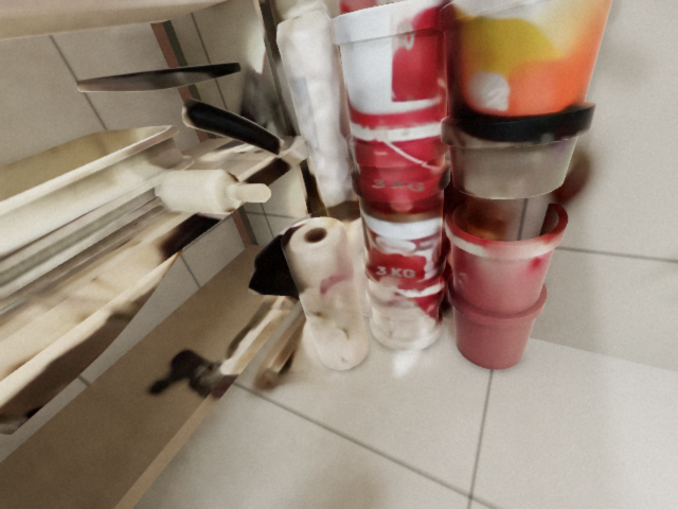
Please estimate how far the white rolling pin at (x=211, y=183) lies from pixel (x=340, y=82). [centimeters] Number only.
32.9

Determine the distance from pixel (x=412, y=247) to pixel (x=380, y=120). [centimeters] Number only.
24.4

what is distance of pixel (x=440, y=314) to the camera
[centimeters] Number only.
81.3

